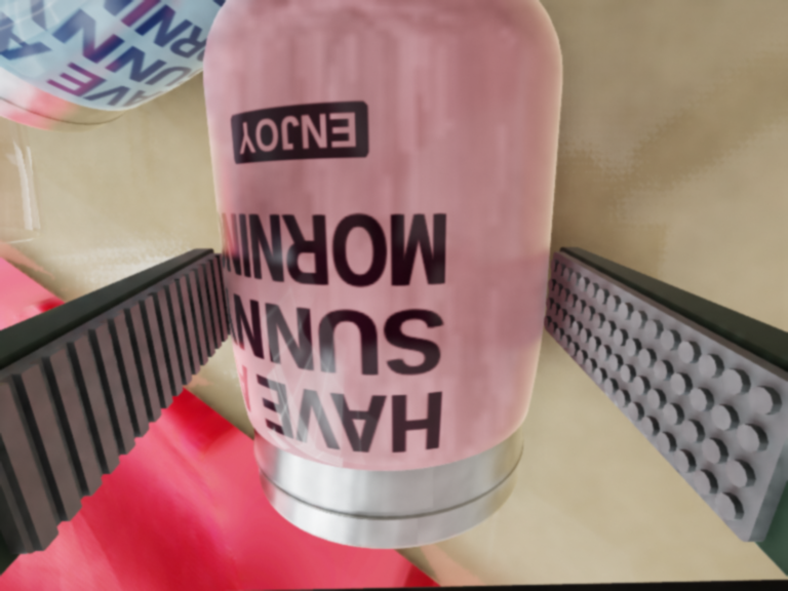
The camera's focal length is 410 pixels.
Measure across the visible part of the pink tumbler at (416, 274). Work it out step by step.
Actual span ≈ 6.9 cm
Opposite edges: (223, 274), (547, 274)
Apparent span = 547 - 223 = 324 px
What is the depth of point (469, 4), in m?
0.066
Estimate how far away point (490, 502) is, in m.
0.098
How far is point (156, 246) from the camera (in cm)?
19.5
